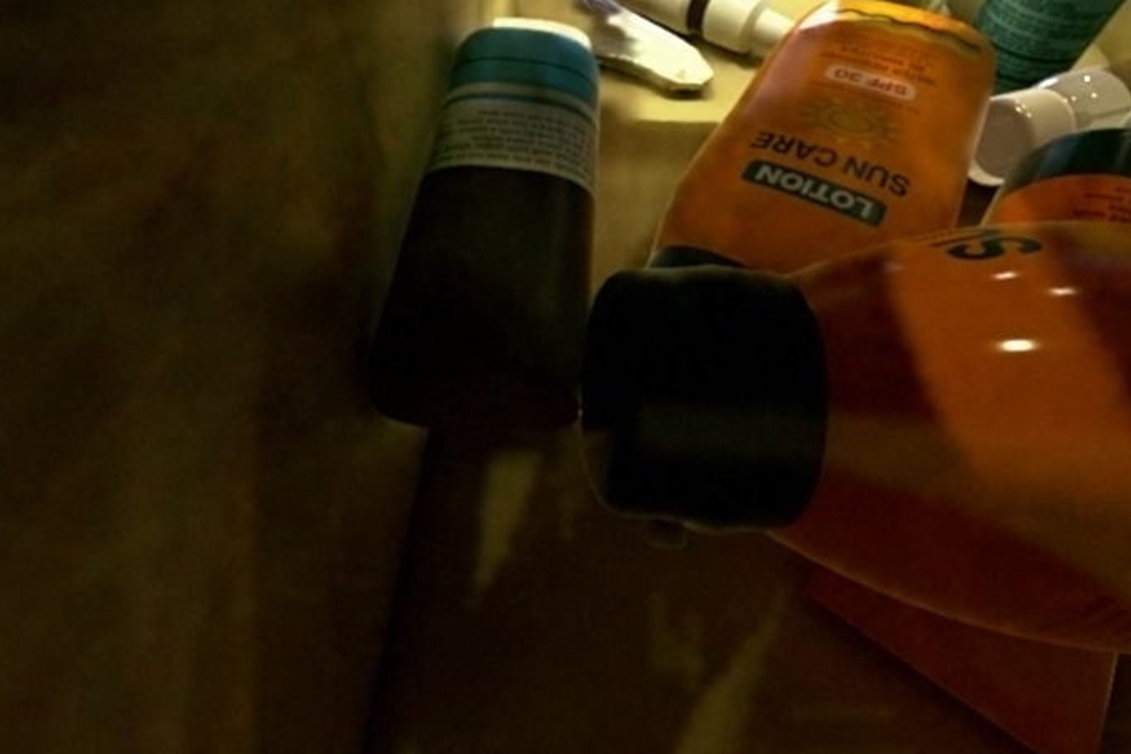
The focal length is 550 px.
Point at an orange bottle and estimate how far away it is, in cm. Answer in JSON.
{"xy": [1072, 357], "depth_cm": 5.4}
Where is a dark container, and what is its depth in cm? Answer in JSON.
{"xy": [462, 332], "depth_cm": 10.1}
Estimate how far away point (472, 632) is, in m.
0.120
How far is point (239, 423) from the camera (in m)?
0.069
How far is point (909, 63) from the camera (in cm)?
16.9
